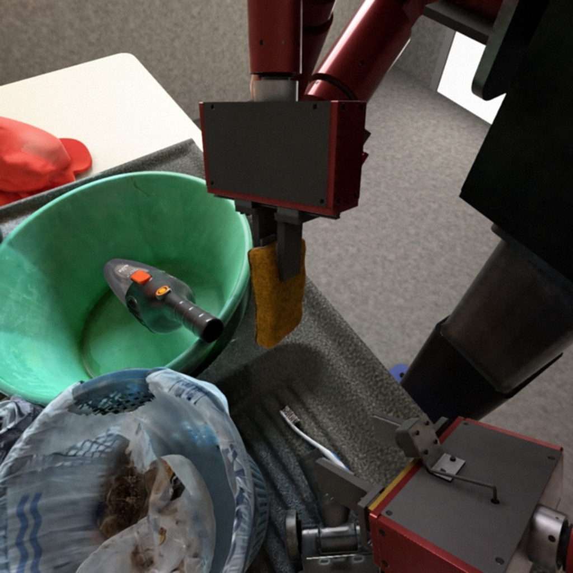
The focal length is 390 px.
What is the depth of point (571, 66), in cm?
33.4
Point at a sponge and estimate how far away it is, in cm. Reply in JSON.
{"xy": [278, 294], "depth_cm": 38.0}
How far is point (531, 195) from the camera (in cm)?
41.7
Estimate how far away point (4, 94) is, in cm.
108.7
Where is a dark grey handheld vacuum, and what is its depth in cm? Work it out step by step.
Pixel: (156, 291)
Edges: (154, 333), (190, 287)
Size in the image = √((190 - 154)² + (333 - 287)²) = 58 px
True size ≈ 9.3 cm
Distance = focal length × true size / size in the image = 390 × 9.3 / 58 = 62.5 cm
